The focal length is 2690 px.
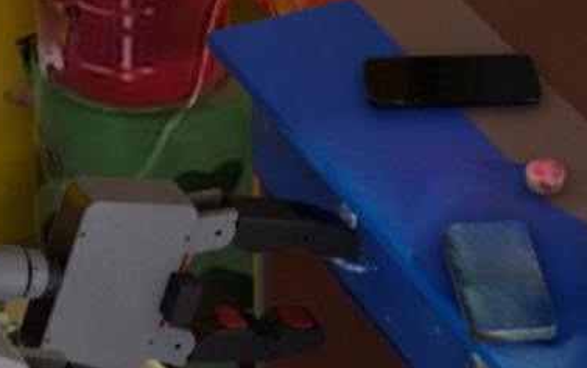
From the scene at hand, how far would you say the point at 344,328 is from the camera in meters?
2.62

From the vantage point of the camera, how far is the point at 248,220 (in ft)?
7.89

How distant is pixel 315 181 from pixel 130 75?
0.68 metres

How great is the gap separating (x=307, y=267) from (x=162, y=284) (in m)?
0.31

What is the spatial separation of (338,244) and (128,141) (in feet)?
2.74

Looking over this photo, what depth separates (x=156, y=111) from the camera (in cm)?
327.8

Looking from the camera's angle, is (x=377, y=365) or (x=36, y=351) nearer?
(x=36, y=351)

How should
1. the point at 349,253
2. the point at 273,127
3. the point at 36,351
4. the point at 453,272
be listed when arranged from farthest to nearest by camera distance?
1. the point at 273,127
2. the point at 349,253
3. the point at 453,272
4. the point at 36,351

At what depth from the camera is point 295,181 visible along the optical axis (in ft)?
8.71

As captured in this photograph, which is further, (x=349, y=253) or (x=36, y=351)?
(x=349, y=253)

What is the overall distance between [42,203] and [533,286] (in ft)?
4.04

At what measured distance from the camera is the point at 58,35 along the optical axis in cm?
324.3

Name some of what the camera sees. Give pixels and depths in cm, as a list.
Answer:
- pink jar [545,180]: 242.0 cm
- black smartphone [469,91]: 255.0 cm
- blue-grey mobile phone [486,292]: 228.6 cm

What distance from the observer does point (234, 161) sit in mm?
3313

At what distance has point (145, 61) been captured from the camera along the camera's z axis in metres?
3.23

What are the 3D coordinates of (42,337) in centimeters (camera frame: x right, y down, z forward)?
(-22.0, 13.5, 236.6)

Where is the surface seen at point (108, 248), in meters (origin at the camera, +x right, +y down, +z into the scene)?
(-0.161, 0.056, 2.344)

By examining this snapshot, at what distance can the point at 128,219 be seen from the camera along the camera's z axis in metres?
2.34
